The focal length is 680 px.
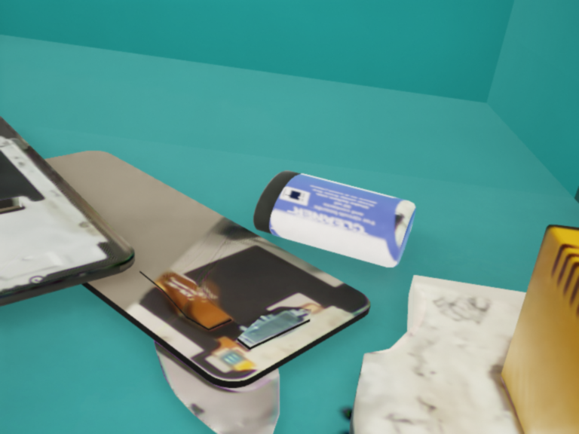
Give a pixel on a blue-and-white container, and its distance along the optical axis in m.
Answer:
[357, 217], 0.247 m

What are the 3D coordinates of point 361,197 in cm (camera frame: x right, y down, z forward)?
(2.7, -0.7, 25.8)

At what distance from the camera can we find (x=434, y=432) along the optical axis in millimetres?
166

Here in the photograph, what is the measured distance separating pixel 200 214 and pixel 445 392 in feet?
0.405

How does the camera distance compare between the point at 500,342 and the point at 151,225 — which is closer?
the point at 500,342

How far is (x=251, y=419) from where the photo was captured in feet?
0.560

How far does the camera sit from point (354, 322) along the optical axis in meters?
0.215

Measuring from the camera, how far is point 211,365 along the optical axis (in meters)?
0.183

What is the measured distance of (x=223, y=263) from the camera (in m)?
0.233

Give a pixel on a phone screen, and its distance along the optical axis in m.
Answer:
[255, 302], 0.214 m

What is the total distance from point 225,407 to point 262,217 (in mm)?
92

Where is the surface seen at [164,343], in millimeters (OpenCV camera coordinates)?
(-35, 36, 190)

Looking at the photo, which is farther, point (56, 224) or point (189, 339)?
point (56, 224)

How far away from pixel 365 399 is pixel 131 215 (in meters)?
0.124

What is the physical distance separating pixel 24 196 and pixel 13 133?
63 millimetres

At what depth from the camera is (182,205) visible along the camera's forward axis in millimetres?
270

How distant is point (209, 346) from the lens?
7.50 inches

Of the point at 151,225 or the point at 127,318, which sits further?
the point at 151,225

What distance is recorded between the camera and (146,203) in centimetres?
26.7
